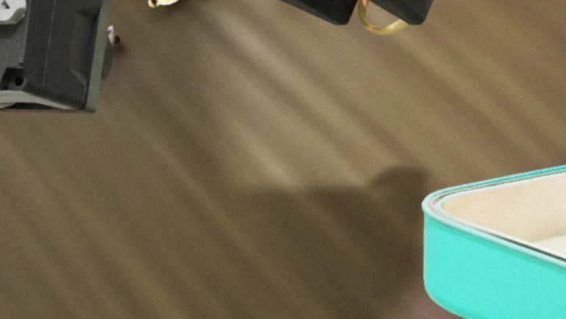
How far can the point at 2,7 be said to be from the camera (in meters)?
0.41

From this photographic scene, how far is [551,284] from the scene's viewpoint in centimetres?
41.3

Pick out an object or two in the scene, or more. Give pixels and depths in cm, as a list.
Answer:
- gold ring (362, 17): 54.3 cm

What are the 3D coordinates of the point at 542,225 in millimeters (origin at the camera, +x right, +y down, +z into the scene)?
(56, 14, 474)

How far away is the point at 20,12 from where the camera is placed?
16.28 inches

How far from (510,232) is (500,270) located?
0.146 ft

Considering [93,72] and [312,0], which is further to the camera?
[312,0]

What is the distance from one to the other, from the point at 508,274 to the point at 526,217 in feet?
0.16

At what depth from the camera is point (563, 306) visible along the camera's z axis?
413 mm

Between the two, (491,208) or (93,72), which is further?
(491,208)

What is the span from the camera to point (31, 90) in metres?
0.42

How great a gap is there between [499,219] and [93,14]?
97mm

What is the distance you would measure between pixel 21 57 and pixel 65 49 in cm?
1.2

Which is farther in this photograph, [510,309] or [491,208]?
[491,208]

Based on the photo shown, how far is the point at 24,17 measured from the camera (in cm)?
41.5

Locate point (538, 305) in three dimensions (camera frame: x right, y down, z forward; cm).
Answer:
(4.8, 2.8, 41.7)

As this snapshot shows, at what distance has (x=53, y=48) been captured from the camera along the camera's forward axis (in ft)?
1.38

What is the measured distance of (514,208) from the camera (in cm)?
46.5
